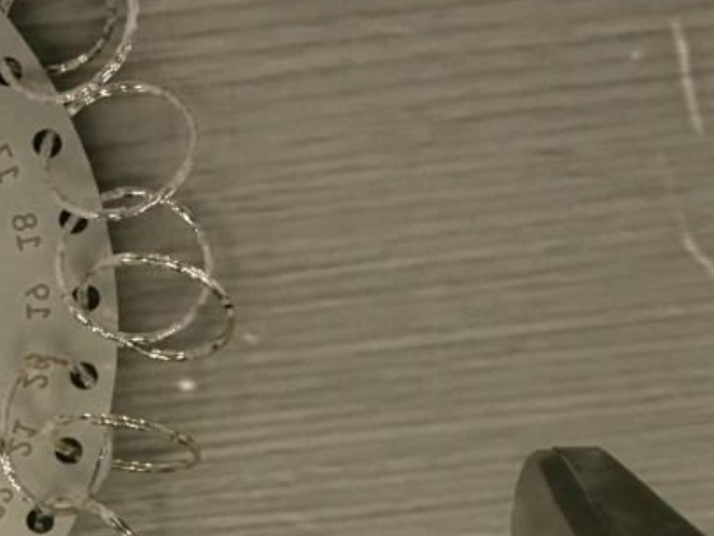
The silver keyring at (6,275) lies at roughly 270 millimeters from the camera.
The segment joining the silver keyring at (6,275) and the surface at (20,327) has a length of 8 millimeters.
The camera sees the surface at (194,286) at a depth of 279 millimeters.
The surface at (311,166) sits 276 millimeters from the camera.
The distance from the camera to the surface at (669,327) comes out to 283 millimeters.
Relative to the camera, the surface at (177,83) sits at a depth of 273 millimeters.
Measured from the camera, the surface at (2,443) is 258 millimeters away.
Looking through the camera, the surface at (394,505) is about 286 millimeters away.
